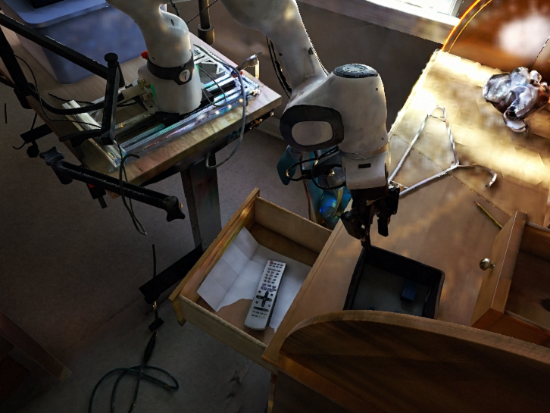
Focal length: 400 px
[INFO] farther target (the remote control near <252, 320>, the surface at <200, 203>): surface at <200, 203>
[INFO] nearer to lens (the block battery near <407, 288> / the clothes hanger near <448, 129>): block battery
[INFO] the surface at <432, 168> rearward offset from the surface at <196, 308> (cm): 21.3
[INFO] distance the remote control near <252, 320> to the surface at <200, 203> (cm): 57.3
[INFO] sensor-to-surface at <424, 132> distance (cm): 116.2
[INFO] the surface at <25, 341> depth from viewpoint (cm): 116.5
[INFO] distance from the clothes hanger near <448, 129> to the block battery near <407, 288> (cm): 56.2
[INFO] lens-to-surface at <395, 258> distance (cm): 84.1
